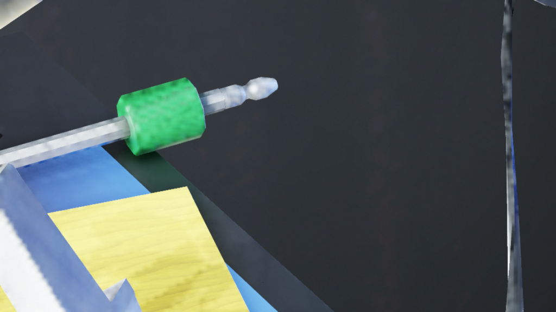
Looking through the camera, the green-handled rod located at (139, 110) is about 69.1 centimetres away.
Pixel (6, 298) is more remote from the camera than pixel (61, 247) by 26.9 centimetres.
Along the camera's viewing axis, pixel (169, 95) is 69.5 centimetres out.
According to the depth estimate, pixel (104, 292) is 37.5 centimetres from the camera.
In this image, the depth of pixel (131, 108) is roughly 69.1 centimetres.
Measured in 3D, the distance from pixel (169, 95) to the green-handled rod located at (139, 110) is 1.1 centimetres.
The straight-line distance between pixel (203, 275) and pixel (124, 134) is 8.5 centimetres.
